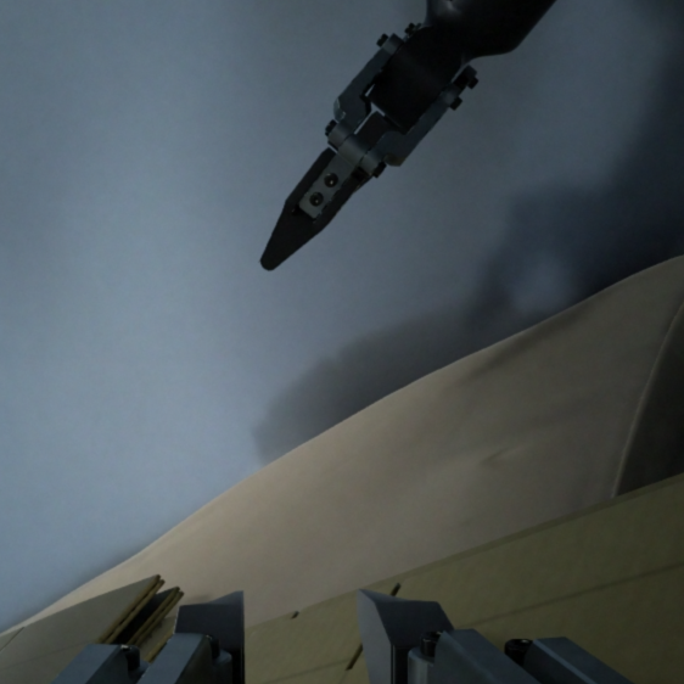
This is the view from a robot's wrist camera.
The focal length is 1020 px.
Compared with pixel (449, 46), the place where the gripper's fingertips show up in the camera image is lower.
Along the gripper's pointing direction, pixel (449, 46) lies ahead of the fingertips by 20.7 centimetres.
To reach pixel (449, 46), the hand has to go right.
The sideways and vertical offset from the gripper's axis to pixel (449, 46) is 6.9 centimetres to the right and 17.1 centimetres up.
